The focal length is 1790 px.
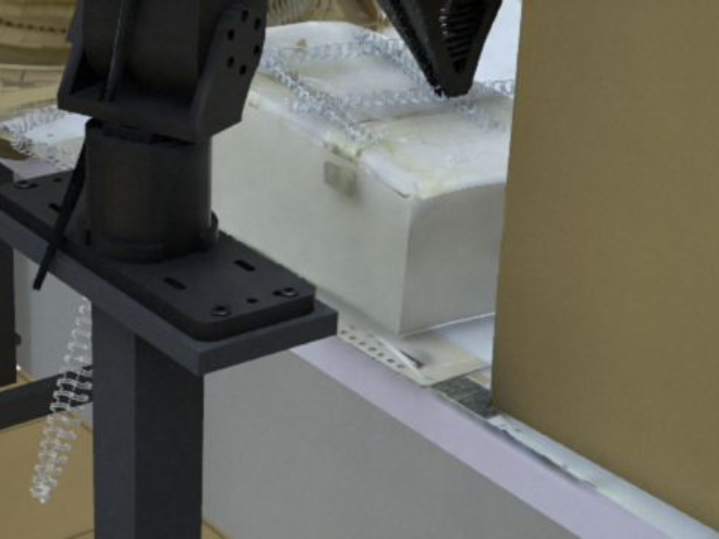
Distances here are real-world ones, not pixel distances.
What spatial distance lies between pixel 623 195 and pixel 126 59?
0.247 meters

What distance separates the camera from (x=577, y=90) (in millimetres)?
869

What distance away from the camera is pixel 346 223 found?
1.057m

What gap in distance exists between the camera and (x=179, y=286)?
85.4cm

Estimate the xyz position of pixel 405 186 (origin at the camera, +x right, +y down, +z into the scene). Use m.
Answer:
(0.026, -0.047, 1.009)

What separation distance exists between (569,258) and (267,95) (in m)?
0.280

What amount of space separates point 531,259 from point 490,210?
4.73 inches

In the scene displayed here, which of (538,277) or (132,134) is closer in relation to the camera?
(132,134)

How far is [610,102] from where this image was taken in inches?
33.65

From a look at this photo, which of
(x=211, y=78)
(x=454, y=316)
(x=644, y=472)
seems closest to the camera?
(x=211, y=78)

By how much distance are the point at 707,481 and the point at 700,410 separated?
0.036 m

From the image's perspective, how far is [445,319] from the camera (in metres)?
1.055

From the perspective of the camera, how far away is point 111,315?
0.865m

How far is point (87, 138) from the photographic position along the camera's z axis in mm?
866

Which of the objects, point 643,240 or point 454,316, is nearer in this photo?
point 643,240

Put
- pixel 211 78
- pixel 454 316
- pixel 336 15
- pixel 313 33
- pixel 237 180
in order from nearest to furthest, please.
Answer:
pixel 211 78 → pixel 454 316 → pixel 237 180 → pixel 313 33 → pixel 336 15

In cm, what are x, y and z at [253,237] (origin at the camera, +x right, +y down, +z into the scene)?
(-6.7, -2.0, 114.1)

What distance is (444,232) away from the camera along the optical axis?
102.4 cm

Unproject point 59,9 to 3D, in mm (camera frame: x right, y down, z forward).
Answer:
(-236, -204, 1409)

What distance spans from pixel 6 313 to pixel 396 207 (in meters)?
1.866

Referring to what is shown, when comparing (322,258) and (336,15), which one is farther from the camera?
(336,15)

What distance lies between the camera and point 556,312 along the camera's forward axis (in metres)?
0.917

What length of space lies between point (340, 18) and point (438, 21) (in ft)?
1.823
